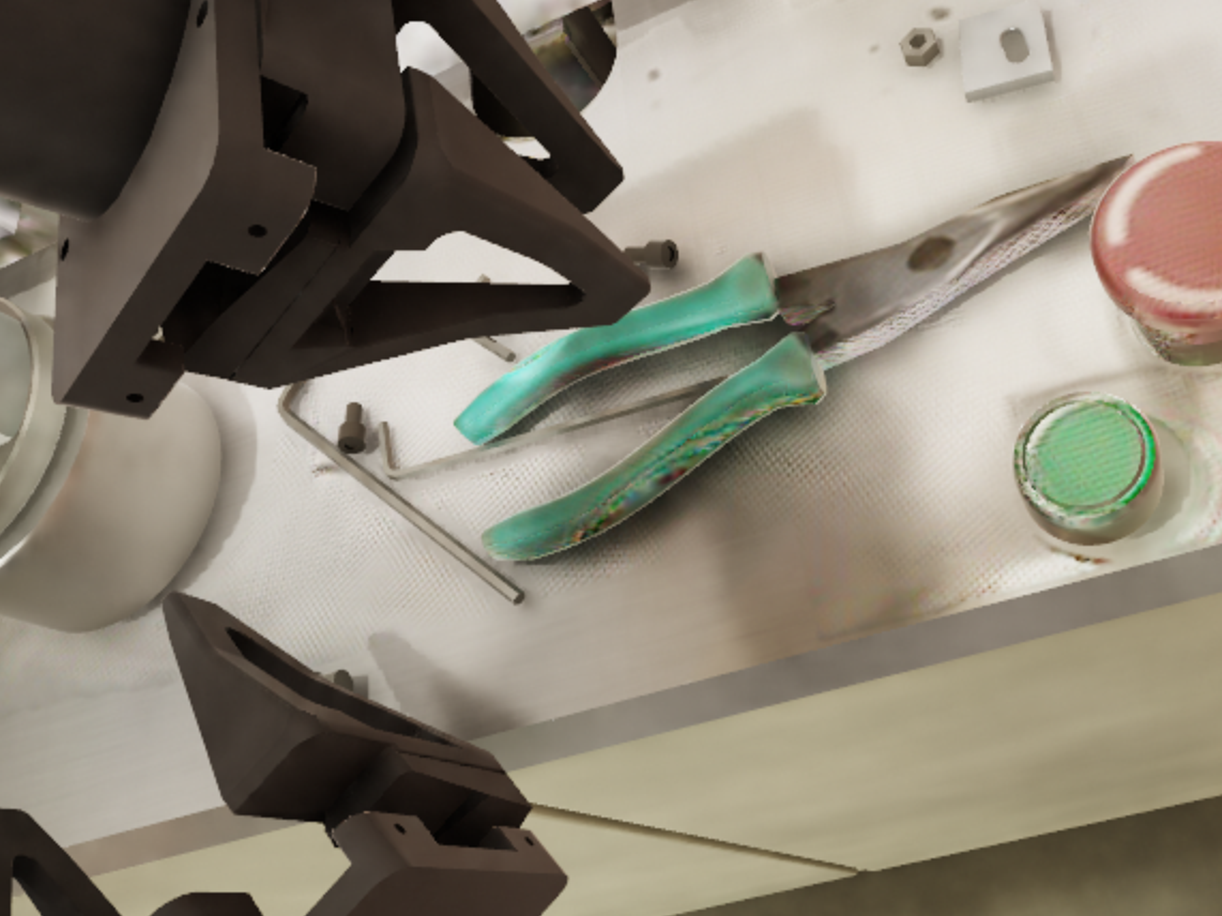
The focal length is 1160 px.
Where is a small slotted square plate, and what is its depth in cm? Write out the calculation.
Position in the image: (1000, 56)
Edge pixels: (961, 61), (1046, 40)
Apparent size = sqrt((1046 - 961)^2 + (61 - 40)^2) = 88 px
True size: about 2.1 cm
Distance = focal length * true size / apparent size = 1160 * 2.1 / 88 = 27.7 cm
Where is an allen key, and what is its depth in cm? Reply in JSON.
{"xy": [392, 474], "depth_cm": 31.1}
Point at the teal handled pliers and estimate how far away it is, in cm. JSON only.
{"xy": [829, 304], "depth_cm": 27.5}
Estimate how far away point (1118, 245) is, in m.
0.225
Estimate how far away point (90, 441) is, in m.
0.298
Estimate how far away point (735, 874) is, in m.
0.798
